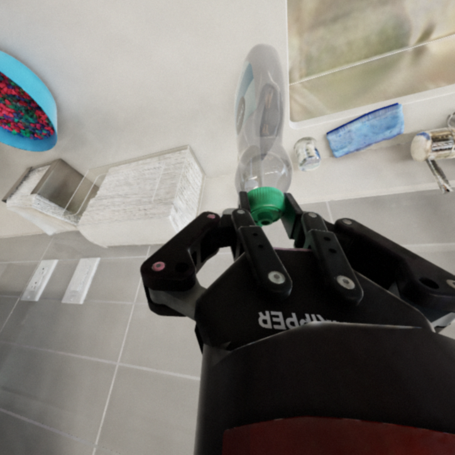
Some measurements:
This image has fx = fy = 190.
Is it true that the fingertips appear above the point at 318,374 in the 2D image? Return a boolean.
True
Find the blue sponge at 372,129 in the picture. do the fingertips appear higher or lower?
Lower
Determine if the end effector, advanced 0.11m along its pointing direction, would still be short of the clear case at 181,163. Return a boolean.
True
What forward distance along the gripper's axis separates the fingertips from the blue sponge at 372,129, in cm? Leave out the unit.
23.7
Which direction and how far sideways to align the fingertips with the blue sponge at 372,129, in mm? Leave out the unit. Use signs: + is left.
-224
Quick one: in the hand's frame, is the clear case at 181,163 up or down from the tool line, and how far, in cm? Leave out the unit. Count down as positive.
3.2
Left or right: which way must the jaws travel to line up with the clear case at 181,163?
left
